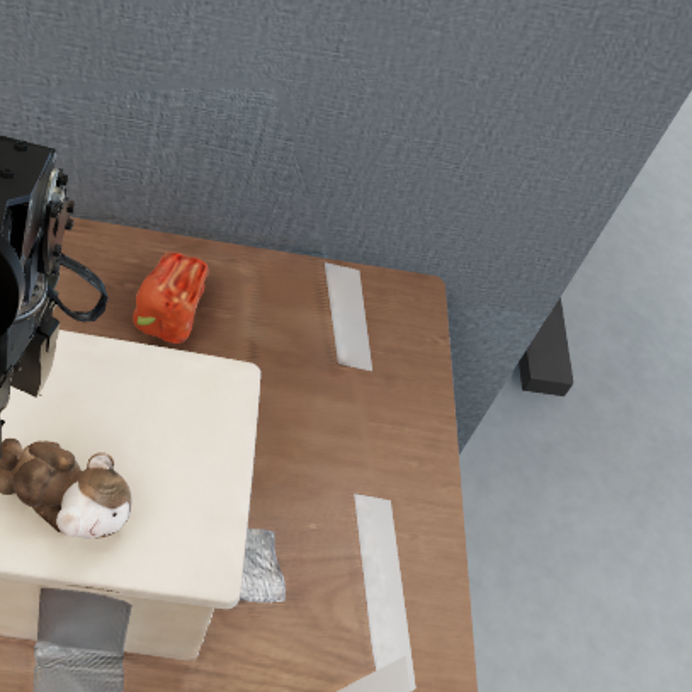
The estimated depth of the point at [16, 628] from the camera is 648 millimetres.
Between the point at [164, 458] and the point at [451, 453], the one that lies farther from the camera is the point at [451, 453].
Seen from the camera, the point at [606, 73] lies at a depth of 763 millimetres.
Comparing the point at [485, 191] with the point at [196, 359], the object at greater depth is the point at [485, 191].
From the viewpoint of this photo, the red toy bell pepper at [162, 296] is 783 millimetres away.
Seen from the camera, the point at [442, 250] lies at a depth of 894 millimetres.
